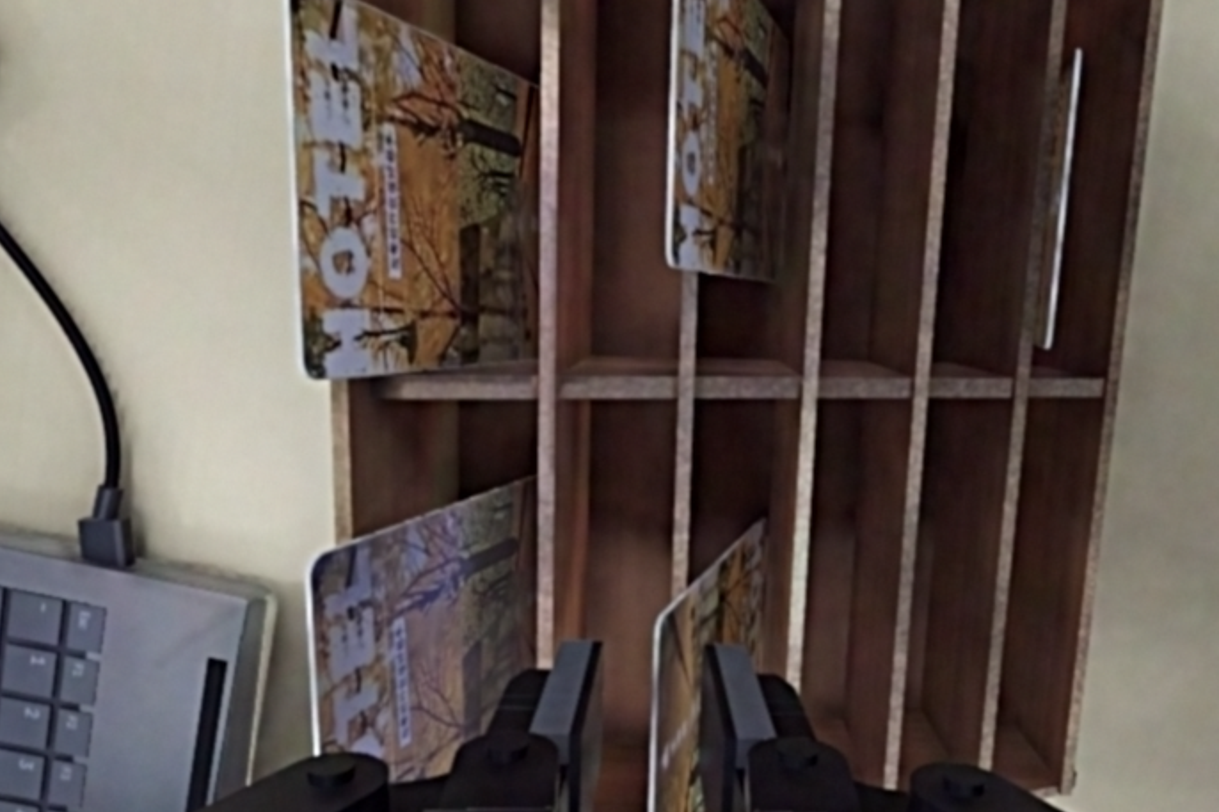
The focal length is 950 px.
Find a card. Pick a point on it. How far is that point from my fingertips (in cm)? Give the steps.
Where the fingertips would meet: pixel (651, 717), depth ≈ 15.0 cm
Card: pixel (416, 262), depth ≈ 15.5 cm
Forward = object depth - fingertip depth = 15.5 - 15.0 = 0.5 cm
Right of the fingertips ≈ -3.9 cm
Down from the fingertips ≈ -7.3 cm
Straight-line distance = sqrt(forward^2 + right^2 + down^2) = sqrt(0.5^2 + (-3.9)^2 + (-7.3)^2) = 8.3 cm
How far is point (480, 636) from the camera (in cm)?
18.6
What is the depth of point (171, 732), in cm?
29.2
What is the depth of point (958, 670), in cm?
23.4
